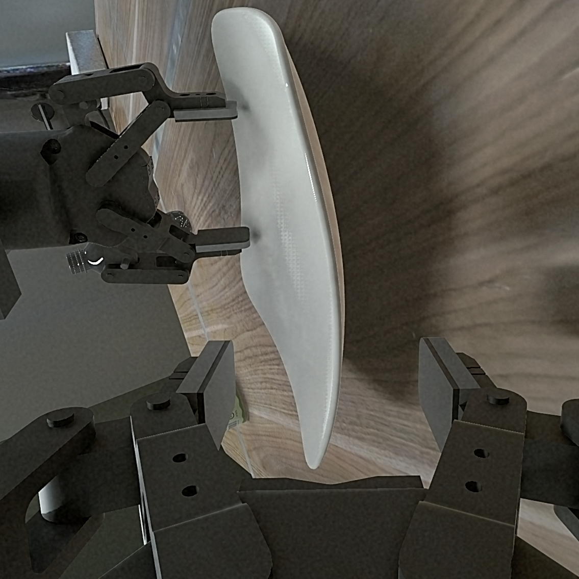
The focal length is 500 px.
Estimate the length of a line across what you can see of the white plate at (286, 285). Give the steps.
Actual span ≈ 20.9 cm
Edges: (259, 9), (317, 467)
Span in the image = sqrt((317 - 259)^2 + (467 - 9)^2) = 462 px
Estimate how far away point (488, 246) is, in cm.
17.5
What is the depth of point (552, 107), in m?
0.14
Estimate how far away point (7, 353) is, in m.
1.72
